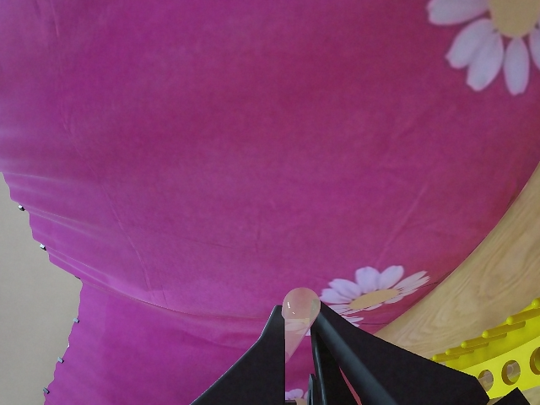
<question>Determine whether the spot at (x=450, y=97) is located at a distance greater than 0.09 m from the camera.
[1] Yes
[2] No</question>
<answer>[1] Yes</answer>
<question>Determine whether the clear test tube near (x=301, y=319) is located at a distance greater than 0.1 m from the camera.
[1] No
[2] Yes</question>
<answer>[1] No</answer>
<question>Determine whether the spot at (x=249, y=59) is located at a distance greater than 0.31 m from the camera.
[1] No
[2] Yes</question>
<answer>[1] No</answer>
